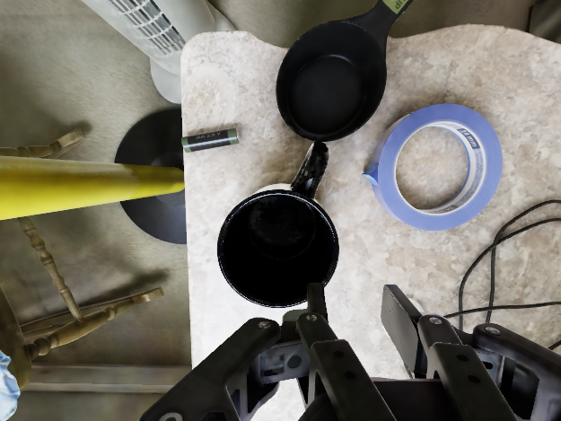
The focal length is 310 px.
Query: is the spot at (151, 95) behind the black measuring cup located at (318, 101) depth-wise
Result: Yes
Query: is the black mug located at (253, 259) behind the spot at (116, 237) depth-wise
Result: No
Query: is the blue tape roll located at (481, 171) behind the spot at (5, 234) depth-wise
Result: No
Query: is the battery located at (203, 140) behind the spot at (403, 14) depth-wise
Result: No
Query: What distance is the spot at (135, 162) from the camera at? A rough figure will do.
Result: About 81 centimeters from the camera.
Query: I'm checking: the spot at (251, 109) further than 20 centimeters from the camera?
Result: Yes
